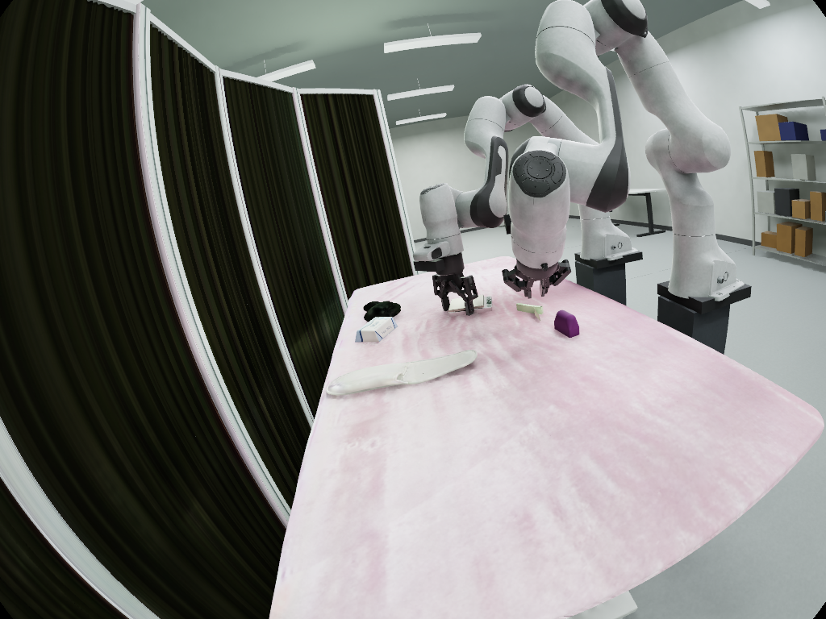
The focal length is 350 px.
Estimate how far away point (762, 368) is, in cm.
120.1
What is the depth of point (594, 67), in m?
0.409
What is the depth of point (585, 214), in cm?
106.3
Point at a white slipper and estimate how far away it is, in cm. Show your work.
Pixel: (416, 372)
Opposite edges: (326, 387), (473, 361)
Size in the image = √((473 - 326)² + (387 - 361)²) = 149 px
Physical size ≈ 28.1 cm
Distance = focal length × physical size / size in the image = 350 × 28.1 / 149 = 66.0 cm
